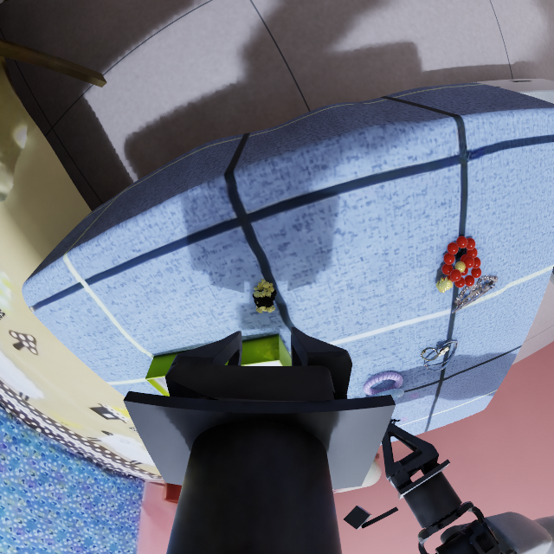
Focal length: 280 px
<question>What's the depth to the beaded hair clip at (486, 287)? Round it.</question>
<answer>9 inches</answer>
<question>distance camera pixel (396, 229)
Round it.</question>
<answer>8 inches</answer>
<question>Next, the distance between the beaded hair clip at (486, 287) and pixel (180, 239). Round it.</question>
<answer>11 inches</answer>
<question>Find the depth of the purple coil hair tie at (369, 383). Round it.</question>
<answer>13 inches</answer>
